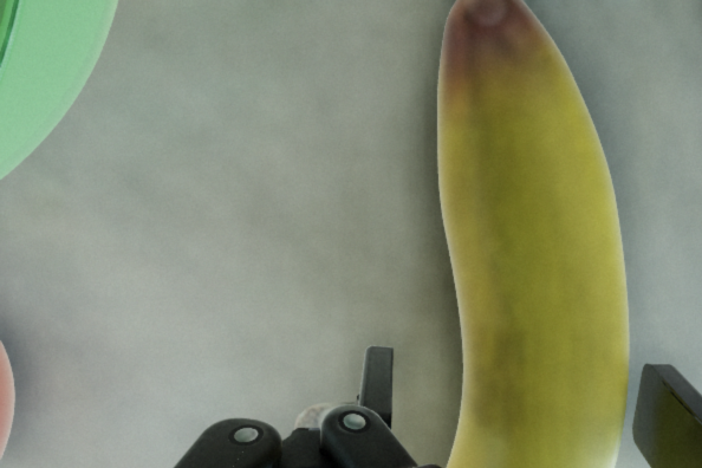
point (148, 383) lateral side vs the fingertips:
left
